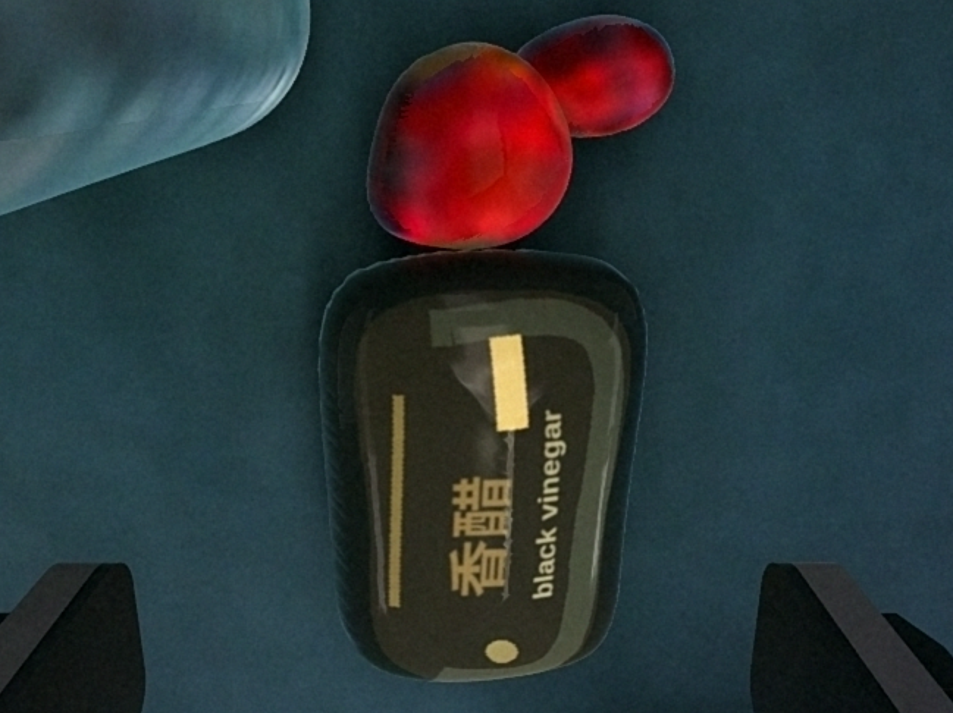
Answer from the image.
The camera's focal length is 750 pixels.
How wide is the black container at pixel [529, 430], for grasping purposes?
Options: 50 mm | 85 mm
50 mm
Along its longest axis, how long is the black container at pixel [529, 430]?
Options: 129 mm | 74 mm
74 mm
Let me know the depth of the black container at pixel [529, 430].
Options: 710 mm | 387 mm | 211 mm | 115 mm
115 mm
